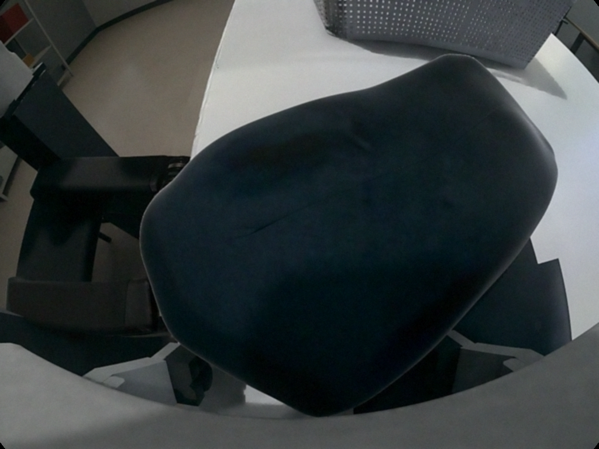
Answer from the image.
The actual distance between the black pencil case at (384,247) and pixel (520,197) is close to 5.7 cm.
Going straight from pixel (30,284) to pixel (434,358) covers 62.0 cm.
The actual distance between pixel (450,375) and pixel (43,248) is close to 86.1 cm.
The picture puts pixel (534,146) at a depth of 7.0 cm.
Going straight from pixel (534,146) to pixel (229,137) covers 11.8 cm.
